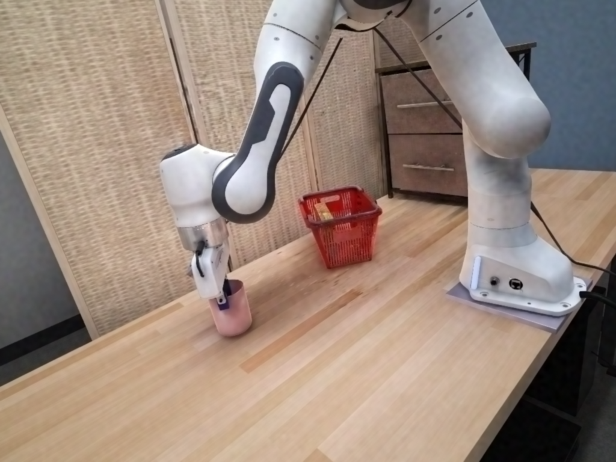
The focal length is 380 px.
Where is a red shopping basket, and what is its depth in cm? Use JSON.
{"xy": [357, 198], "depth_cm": 117.8}
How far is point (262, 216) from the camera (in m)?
0.623
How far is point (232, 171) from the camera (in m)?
0.579
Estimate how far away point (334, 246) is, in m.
1.029
